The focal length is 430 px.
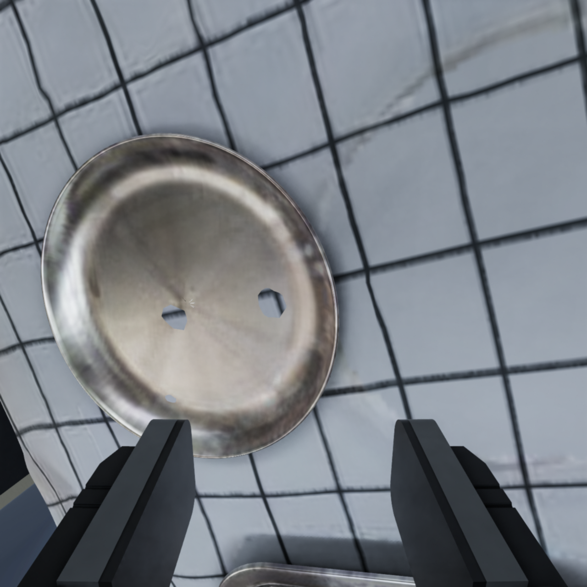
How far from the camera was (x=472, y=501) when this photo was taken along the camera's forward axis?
63mm

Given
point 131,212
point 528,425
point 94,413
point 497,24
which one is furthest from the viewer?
point 94,413

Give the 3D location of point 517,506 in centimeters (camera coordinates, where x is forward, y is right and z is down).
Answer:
(16.8, 8.7, 8.3)

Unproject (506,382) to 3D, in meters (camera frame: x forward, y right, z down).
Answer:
(0.158, 0.078, 0.032)

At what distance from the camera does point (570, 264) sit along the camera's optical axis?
0.462 feet

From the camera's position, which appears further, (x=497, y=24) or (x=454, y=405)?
(x=454, y=405)

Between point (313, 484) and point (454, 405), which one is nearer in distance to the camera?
point (454, 405)

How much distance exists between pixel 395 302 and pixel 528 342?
4.8 centimetres

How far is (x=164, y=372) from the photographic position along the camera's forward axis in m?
0.204

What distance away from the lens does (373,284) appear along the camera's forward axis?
16.3cm

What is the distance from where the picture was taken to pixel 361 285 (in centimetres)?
16.5

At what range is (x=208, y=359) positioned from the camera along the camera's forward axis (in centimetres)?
19.4

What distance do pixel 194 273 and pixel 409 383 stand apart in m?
0.099

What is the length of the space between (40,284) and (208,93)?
12.9 cm

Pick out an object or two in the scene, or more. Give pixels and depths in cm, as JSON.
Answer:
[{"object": "silver metal plate", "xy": [127, 229], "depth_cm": 18.9}]

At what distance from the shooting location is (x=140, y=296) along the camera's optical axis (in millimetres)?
197

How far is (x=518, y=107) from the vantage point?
13.3 cm

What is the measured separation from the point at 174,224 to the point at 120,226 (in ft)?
0.091
